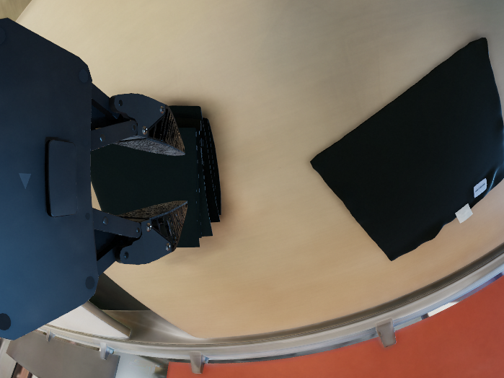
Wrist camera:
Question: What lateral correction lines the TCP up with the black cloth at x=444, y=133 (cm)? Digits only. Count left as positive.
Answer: -30.9

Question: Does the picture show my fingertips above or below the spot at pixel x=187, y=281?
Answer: above

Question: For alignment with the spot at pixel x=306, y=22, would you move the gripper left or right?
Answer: right

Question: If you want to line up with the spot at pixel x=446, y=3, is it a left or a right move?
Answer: right

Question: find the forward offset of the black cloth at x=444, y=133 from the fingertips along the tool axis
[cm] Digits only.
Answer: 13.1

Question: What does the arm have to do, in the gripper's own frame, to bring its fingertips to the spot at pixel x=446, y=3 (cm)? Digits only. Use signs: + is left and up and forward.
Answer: (-28.5, 20.3, 3.2)

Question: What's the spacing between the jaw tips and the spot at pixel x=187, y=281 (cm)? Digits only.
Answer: 36.9

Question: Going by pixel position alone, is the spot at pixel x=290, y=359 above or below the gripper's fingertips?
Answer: below

